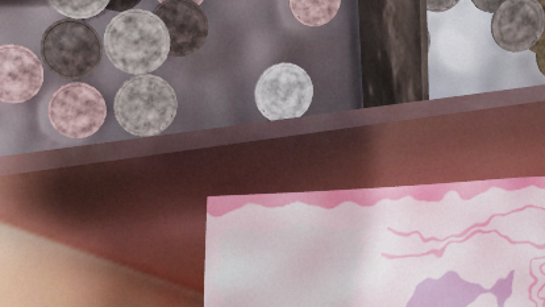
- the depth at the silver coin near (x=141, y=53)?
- Looks like 29 centimetres.
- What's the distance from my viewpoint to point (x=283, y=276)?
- It's about 19 centimetres away.
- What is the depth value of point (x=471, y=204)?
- About 20 centimetres.
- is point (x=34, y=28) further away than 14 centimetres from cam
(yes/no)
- yes
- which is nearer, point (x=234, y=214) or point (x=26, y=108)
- It looks like point (x=234, y=214) is nearer.
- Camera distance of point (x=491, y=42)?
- The camera is 33 centimetres from point (x=491, y=42).
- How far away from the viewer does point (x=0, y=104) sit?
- 28 centimetres from the camera.
